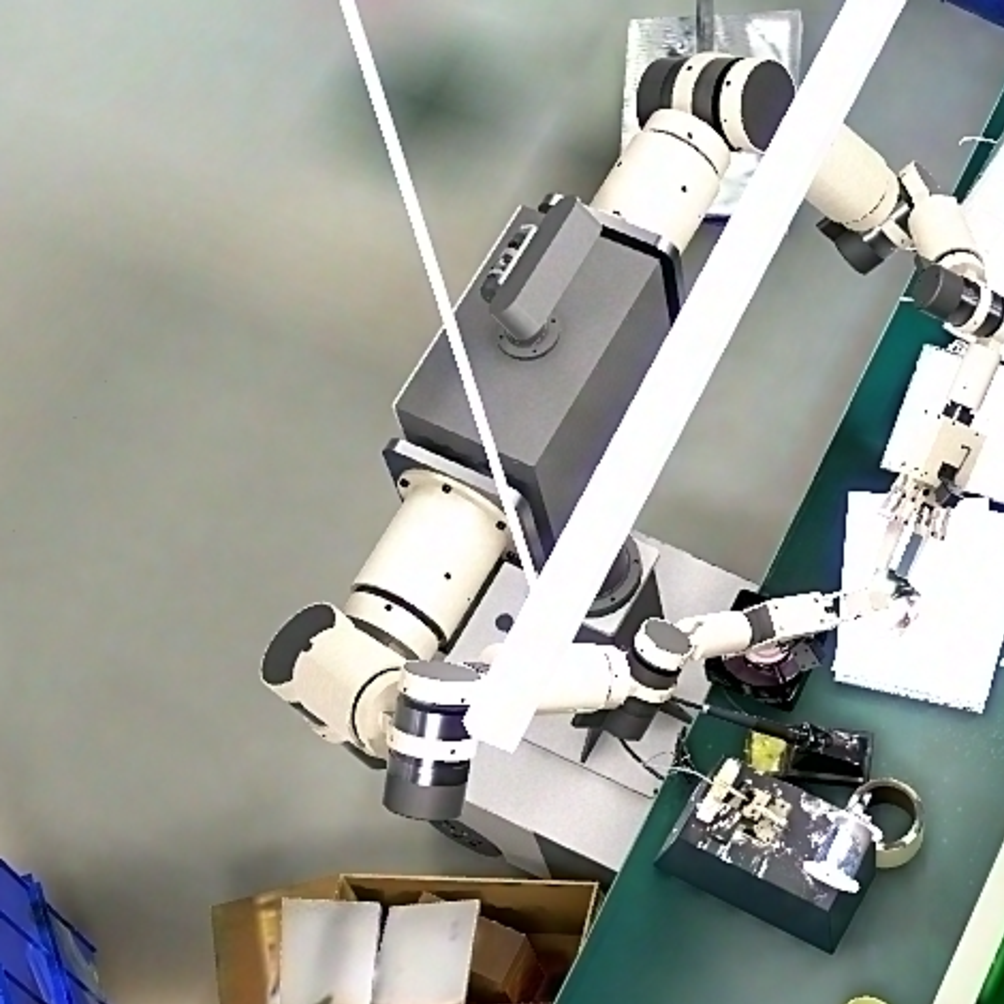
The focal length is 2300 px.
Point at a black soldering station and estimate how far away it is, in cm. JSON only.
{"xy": [693, 853], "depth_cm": 265.7}
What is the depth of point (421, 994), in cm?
328.8
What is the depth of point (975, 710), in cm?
284.4
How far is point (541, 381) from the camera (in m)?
2.462
